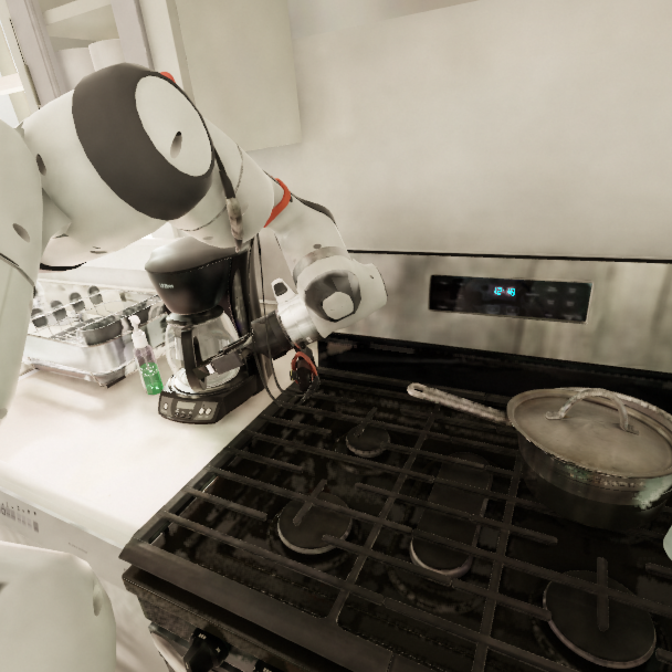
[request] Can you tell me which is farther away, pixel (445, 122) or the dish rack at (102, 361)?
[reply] The dish rack at (102, 361)
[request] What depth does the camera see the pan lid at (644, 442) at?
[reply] Approximately 540 mm
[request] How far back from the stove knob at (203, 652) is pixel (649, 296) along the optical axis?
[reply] Approximately 162 mm
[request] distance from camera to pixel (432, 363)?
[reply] Approximately 899 mm
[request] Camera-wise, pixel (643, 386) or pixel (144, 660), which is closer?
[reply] Pixel (643, 386)
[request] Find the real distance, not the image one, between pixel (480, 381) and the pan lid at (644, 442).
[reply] Approximately 341 mm
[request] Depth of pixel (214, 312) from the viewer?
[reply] Approximately 900 mm
